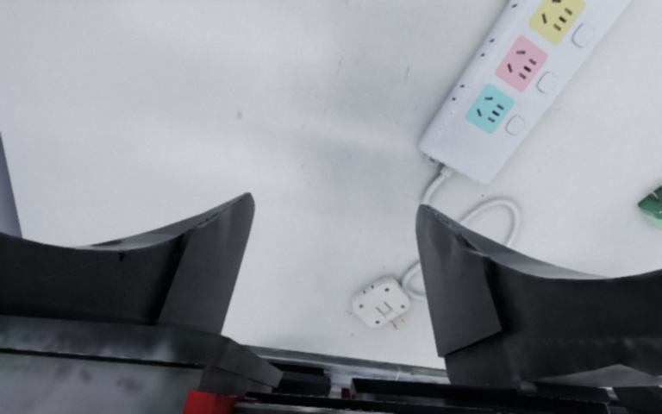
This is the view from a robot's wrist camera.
checking depth order, the white power strip at (529, 47) or the white plug adapter at (392, 302) nearer the camera?
Answer:
white power strip
For this photo, is the white power cord at (484, 206) or point (421, 57) closer to the camera?
Answer:
point (421, 57)
From the camera, how far is point (25, 217), in inches? Just the number.
Answer:
12.9
the depth at point (420, 71), in inches? Just the number.
Answer:
11.3
What's the camera depth reading for point (508, 350), in inches? Just the number.
Answer:
3.0
